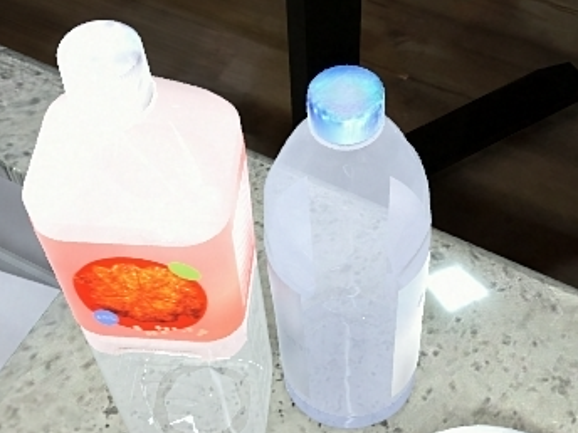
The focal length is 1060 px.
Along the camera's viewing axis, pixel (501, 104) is one hundred seventy-five centimetres out.
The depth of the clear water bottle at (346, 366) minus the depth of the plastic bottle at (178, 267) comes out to eleven centimetres.
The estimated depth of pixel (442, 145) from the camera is one hundred seventy-one centimetres.
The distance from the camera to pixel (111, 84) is thirty-eight centimetres.
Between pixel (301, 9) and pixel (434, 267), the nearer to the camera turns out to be pixel (434, 267).
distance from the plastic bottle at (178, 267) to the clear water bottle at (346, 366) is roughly fifteen centimetres
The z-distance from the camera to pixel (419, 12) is two hundred one centimetres.
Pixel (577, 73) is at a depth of one hundred eighty-one centimetres.
